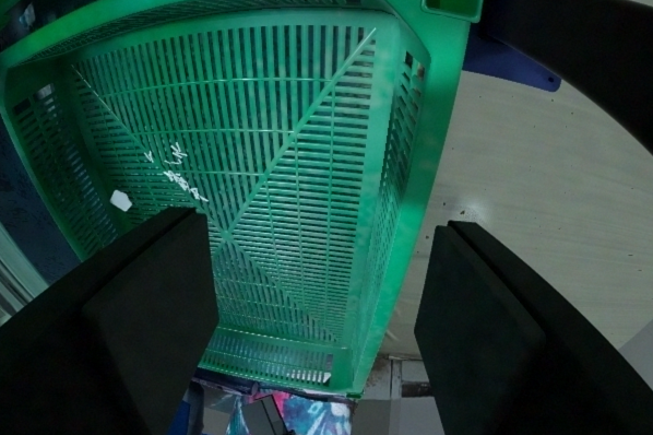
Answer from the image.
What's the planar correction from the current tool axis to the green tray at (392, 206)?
right: 3.6 centimetres; down: 1.5 centimetres
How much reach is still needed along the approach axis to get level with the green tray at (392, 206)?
11.1 centimetres
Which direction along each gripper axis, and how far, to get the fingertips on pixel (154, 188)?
left: 15.0 centimetres; down: 1.7 centimetres; forward: 18.3 centimetres
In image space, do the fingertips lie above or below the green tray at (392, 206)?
below
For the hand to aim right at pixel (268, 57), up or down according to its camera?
up
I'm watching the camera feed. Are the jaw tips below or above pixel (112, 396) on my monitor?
above
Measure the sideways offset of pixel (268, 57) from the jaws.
left: 3.4 centimetres
